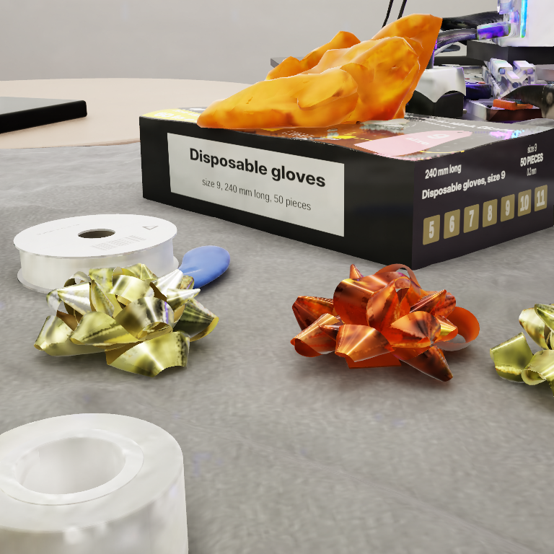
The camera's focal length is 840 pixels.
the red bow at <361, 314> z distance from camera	31.6 cm.
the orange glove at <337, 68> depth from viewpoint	50.2 cm.
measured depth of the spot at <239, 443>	25.8 cm.
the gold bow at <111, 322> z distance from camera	31.3 cm.
